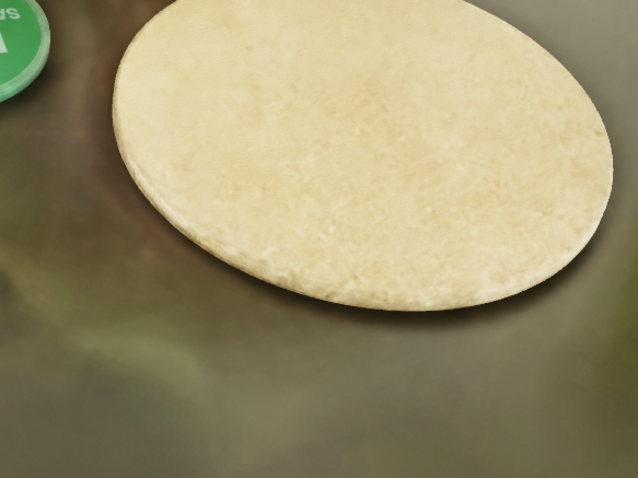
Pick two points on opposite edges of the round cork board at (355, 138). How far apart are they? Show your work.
Real size ≈ 18.0 cm
Endpoints: (116, 78), (607, 201)
Apparent size = √((607 − 116)² + (201 − 78)²) = 506 px
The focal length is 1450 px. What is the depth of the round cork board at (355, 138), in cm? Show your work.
Depth = focal length × real size / apparent size = 1450 × 18.0 / 506 = 51.6 cm
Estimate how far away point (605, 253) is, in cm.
50.2
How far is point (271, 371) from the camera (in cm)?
45.0
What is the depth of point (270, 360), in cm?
45.3
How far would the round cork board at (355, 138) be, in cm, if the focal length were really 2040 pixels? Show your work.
Depth = focal length × real size / apparent size = 2040 × 18.0 / 506 = 72.6 cm
